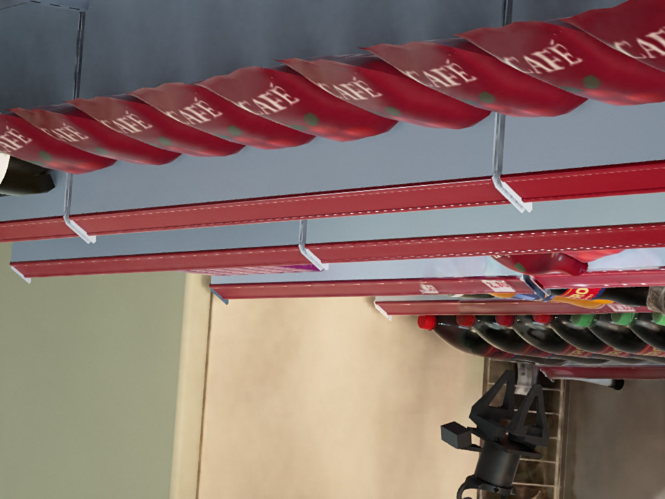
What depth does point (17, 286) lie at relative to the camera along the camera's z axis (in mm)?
4776

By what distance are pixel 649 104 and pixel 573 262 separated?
1.209 meters

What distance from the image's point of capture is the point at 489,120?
2.362 meters

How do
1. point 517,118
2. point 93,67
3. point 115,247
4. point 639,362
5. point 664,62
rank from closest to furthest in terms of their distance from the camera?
point 664,62 → point 517,118 → point 93,67 → point 115,247 → point 639,362

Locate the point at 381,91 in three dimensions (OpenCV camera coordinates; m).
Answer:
(0.046, -0.146, 2.297)

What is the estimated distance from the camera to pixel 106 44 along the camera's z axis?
3039 mm

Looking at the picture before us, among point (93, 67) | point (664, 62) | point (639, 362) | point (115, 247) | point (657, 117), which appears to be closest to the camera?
point (664, 62)

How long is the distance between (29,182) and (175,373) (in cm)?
119.1

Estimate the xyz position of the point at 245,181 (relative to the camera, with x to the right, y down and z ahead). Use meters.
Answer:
(-0.096, -0.075, 2.728)

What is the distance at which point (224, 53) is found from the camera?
2.796 m

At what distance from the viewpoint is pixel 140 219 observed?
2946 millimetres

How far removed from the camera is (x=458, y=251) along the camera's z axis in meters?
3.017

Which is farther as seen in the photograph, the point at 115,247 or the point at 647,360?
the point at 647,360

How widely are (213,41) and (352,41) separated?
0.954ft

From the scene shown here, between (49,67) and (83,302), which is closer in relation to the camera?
(49,67)

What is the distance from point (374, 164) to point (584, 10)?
34.7 cm

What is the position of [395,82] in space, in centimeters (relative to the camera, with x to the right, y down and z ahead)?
(5.9, -15.4, 229.1)

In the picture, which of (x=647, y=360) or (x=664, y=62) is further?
(x=647, y=360)

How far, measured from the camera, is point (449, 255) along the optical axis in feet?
9.965

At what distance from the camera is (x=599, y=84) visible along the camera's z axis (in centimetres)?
209.2

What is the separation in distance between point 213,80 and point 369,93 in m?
0.215

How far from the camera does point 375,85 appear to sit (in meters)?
2.288

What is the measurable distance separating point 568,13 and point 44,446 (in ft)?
8.279
